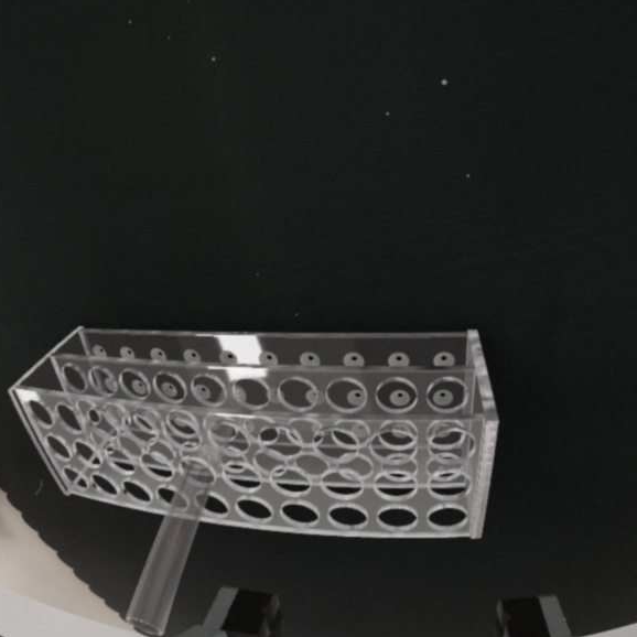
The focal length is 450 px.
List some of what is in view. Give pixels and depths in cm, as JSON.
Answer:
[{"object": "clear test tube rack", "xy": [432, 428], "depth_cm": 17.0}]

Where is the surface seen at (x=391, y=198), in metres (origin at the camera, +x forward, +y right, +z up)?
(0.203, 0.033, 0.056)

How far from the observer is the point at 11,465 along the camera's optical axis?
0.396 m

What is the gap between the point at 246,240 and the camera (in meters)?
0.228

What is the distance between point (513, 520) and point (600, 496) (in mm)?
68

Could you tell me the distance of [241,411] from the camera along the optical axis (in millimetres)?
186

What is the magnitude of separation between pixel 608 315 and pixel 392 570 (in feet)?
0.901

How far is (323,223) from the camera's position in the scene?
0.707 ft

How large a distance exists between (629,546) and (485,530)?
0.148m

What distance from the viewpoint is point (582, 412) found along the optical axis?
0.238 m

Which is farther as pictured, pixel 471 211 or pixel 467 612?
pixel 467 612

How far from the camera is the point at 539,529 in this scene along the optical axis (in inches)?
11.56

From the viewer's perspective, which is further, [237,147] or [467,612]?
[467,612]

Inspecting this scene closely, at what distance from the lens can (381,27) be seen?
16.8 centimetres

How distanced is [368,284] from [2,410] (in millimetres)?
364

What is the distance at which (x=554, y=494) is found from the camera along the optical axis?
0.273 m

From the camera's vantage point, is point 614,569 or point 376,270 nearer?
point 376,270

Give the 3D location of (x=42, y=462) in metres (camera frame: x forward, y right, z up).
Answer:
(0.373, -0.274, -0.137)
